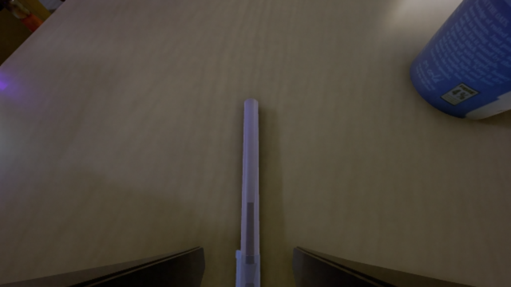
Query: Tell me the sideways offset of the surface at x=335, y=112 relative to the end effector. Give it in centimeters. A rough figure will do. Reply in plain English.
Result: The left-right offset of the surface at x=335, y=112 with respect to the end effector is 6 cm right.
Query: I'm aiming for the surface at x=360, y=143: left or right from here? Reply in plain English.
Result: With respect to the fingers, the surface at x=360, y=143 is located on the right.
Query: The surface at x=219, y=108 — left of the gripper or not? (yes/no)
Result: Yes
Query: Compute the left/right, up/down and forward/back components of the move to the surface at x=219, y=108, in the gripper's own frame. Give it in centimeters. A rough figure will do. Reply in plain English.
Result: Using the gripper's own axes, the move from the fingertips to the surface at x=219, y=108 is 2 cm left, 5 cm up and 8 cm forward.
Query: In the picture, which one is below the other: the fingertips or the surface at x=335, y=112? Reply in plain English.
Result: The fingertips appear below the surface at x=335, y=112 in the picture.
